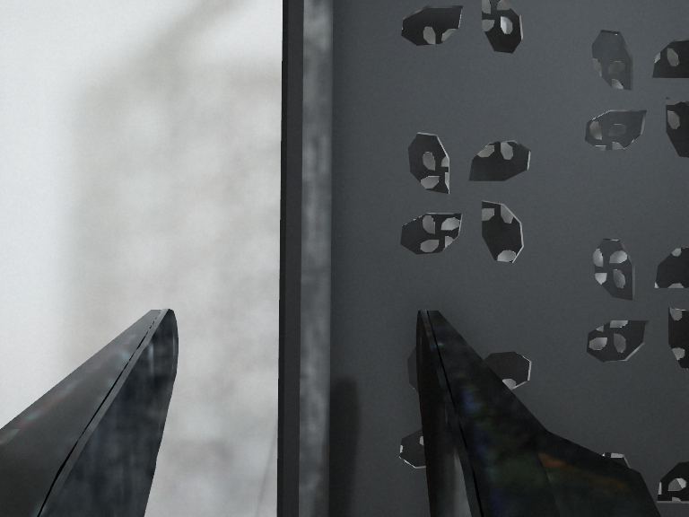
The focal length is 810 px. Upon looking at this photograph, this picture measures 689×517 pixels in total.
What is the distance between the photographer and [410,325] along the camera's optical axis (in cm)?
10.9

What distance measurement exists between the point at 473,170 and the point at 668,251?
25.6 centimetres

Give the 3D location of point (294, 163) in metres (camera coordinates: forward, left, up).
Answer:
(0.073, 0.005, 0.009)

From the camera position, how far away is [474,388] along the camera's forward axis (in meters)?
0.067

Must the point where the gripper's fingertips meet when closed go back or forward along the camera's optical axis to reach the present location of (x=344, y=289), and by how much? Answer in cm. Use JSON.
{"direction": "forward", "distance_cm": 1.9}

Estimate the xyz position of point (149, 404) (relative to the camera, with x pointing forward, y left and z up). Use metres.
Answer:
(0.077, 0.018, -0.014)

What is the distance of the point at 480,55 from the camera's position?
110mm

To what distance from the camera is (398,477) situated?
108 mm

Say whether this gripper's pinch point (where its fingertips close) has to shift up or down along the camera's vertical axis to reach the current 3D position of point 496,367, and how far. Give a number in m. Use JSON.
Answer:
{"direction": "down", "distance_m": 0.040}

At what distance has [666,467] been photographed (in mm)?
107

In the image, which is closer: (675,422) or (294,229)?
(294,229)

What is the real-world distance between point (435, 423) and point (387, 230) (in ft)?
0.140

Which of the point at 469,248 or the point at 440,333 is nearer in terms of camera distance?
the point at 440,333

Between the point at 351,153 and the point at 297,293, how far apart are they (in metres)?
0.041

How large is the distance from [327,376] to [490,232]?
0.877 feet

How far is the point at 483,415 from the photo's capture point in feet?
0.205

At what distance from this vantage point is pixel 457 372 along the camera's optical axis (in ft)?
0.229

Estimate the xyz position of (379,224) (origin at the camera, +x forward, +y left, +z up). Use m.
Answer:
(0.109, -0.005, 0.005)

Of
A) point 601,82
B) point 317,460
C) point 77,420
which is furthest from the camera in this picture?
point 601,82

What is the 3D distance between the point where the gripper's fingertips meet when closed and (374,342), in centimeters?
2.1

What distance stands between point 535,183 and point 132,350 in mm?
60

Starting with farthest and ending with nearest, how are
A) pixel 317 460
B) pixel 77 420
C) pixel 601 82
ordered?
pixel 601 82, pixel 317 460, pixel 77 420

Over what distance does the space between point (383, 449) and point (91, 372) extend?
0.161 feet

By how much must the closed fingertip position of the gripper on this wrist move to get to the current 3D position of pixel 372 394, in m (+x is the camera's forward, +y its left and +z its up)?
(0.019, -0.009, -0.011)

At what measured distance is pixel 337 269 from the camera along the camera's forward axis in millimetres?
109

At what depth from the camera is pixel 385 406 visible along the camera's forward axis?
0.108m
